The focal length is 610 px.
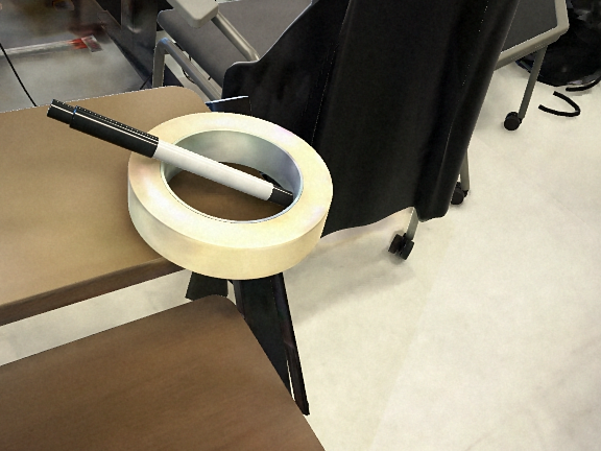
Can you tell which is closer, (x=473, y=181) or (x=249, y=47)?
(x=249, y=47)

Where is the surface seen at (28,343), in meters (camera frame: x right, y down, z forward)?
(-0.533, 0.233, 1.176)

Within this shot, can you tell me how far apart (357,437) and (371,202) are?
0.459m

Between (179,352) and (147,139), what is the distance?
173 millimetres

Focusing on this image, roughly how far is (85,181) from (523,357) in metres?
1.304

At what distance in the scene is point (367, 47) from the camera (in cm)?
93.6

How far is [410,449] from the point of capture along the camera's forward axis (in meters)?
1.207

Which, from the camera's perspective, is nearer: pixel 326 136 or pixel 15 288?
pixel 15 288

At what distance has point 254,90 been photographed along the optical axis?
3.035 ft

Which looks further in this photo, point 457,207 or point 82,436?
point 457,207

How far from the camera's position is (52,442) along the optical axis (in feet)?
1.193

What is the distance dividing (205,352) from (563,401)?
3.862 feet

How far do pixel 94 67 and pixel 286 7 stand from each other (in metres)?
0.811

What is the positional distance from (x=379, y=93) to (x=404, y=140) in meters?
0.166

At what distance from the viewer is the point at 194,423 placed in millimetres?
392

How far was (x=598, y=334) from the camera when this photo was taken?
1.542m

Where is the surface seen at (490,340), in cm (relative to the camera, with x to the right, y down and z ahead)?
(44.0, 26.7, 145.0)

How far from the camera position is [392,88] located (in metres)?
1.028

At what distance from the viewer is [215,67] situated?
44.42 inches

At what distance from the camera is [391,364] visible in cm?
133.8

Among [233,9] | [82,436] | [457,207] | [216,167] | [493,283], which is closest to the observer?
[216,167]

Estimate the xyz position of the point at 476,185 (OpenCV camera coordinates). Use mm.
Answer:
(526, -121, 1874)

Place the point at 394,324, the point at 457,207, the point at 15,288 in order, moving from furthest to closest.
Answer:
1. the point at 457,207
2. the point at 394,324
3. the point at 15,288
